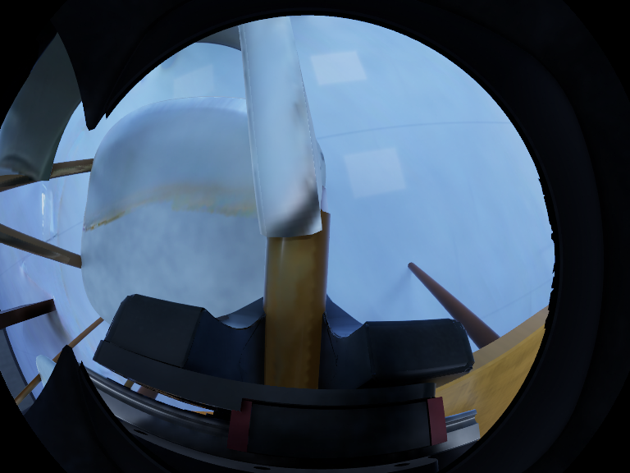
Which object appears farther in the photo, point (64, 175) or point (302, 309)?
point (64, 175)

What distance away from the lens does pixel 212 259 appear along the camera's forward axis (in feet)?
0.955

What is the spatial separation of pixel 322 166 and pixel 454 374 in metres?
0.297

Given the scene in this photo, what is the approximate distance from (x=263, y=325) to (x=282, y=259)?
0.027 meters

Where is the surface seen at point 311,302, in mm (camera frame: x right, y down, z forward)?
(-1, 25, 86)

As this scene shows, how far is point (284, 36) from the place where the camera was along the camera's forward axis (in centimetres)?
6.7

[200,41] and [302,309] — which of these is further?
[200,41]

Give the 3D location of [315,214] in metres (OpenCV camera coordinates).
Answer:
(0.000, -0.007, 0.080)

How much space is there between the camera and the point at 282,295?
0.083 meters

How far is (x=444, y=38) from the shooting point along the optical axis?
0.010 m

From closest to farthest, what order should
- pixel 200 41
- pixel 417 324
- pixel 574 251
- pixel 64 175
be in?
pixel 574 251, pixel 417 324, pixel 200 41, pixel 64 175

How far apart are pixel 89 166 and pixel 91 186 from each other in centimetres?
4.4

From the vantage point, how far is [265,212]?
3.11 inches

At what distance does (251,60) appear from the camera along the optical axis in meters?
0.070

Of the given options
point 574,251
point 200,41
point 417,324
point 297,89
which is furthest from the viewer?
point 200,41

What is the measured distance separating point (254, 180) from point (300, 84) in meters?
0.040

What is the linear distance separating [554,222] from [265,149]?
0.079 meters

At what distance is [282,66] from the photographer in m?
0.070

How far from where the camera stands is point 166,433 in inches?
0.90

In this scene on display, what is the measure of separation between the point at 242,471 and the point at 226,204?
29.4 centimetres

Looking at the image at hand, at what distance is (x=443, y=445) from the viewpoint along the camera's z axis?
0.079 ft

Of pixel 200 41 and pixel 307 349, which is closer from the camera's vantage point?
pixel 307 349

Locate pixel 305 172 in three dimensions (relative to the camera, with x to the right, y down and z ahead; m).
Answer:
(-0.003, -0.021, 0.077)
